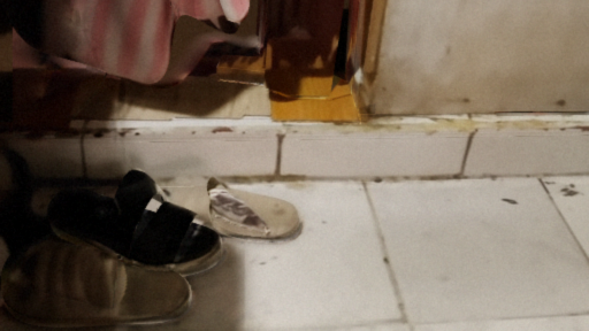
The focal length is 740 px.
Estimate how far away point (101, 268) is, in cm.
96.3
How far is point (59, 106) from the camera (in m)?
1.145
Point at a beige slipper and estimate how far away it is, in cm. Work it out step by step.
Location: (267, 215)
Edges: (210, 202), (297, 231)
Size in the image = √((297 - 210)² + (231 - 202)²) = 92 px
True size ≈ 13.7 cm
Depth = focal length · true size / size in the image = 740 · 13.7 / 92 = 110.2 cm
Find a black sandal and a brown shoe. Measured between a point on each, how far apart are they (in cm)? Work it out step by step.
Black sandal: pixel (159, 238), depth ≈ 101.0 cm
Brown shoe: pixel (84, 274), depth ≈ 96.2 cm
Gap across the image ≈ 9.8 cm
Depth gap = 101.0 - 96.2 = 4.8 cm
Total distance = √(gap across the image² + depth gap²) = √(9.8² + 4.8²) = 10.9 cm
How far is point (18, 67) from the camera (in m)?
1.225
